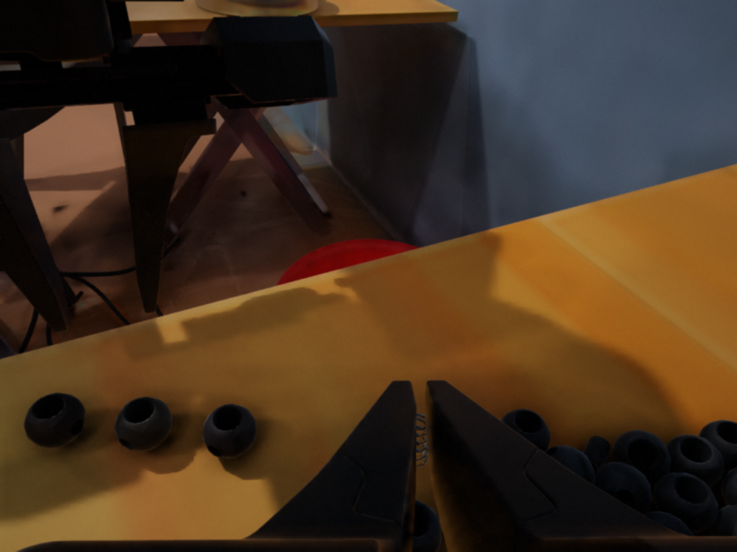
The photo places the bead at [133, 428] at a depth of one hundred sixty-two millimetres.
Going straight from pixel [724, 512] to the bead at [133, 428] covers one hundred ninety millimetres.
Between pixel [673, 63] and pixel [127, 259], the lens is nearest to pixel [673, 63].
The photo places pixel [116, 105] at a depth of one thousand twenty-eight millimetres.
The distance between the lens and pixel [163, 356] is two hundred six millimetres.
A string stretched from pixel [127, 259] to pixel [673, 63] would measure nine hundred sixty-eight millimetres.
